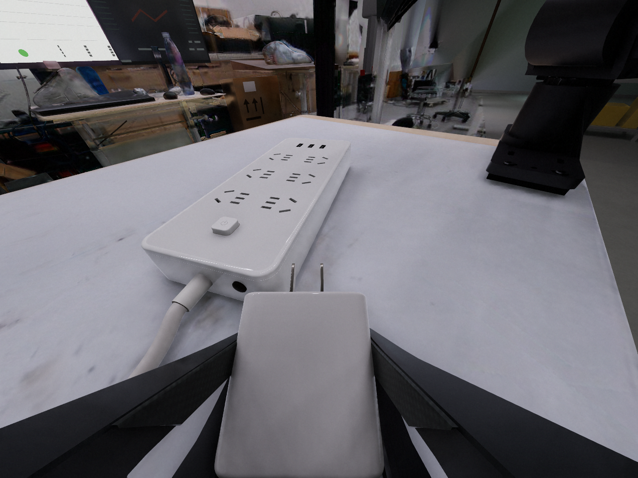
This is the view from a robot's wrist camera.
Which would the camera see as farther away: the white wall charger plug at (317, 369) or the white power strip at (214, 255)?
white power strip

Is the surface at (243, 357) nearer than 15 cm to the camera or not?
Yes

What's the camera's distance to the surface at (394, 388)? In centimetres, please. A rough figure will do. Digits only.
5

Estimate how far the white power strip at (214, 255) lies from the white wall charger plug at (317, 369) in the physical scene. In centimetres, please. A rough figure will do. Digits only.
8

Which has the larger distance to the camera, the surface at (391, 436) or the surface at (595, 10)?
surface at (595, 10)

farther from camera: the surface at (462, 466) or the surface at (228, 199)?
surface at (228, 199)

